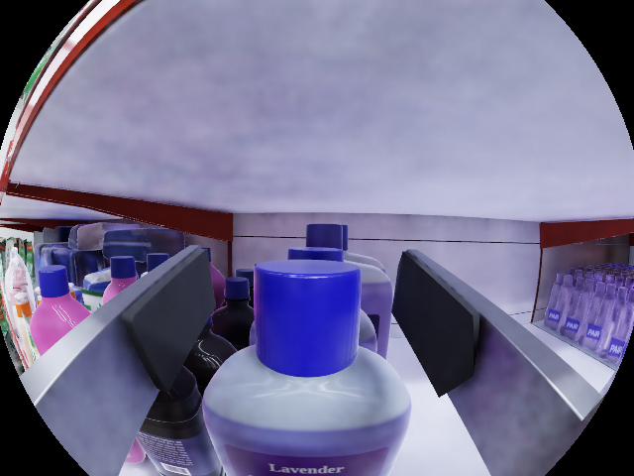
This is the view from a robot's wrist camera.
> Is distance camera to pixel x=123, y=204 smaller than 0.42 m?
yes
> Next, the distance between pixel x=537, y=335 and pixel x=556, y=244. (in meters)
0.241
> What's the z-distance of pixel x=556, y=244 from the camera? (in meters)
0.350
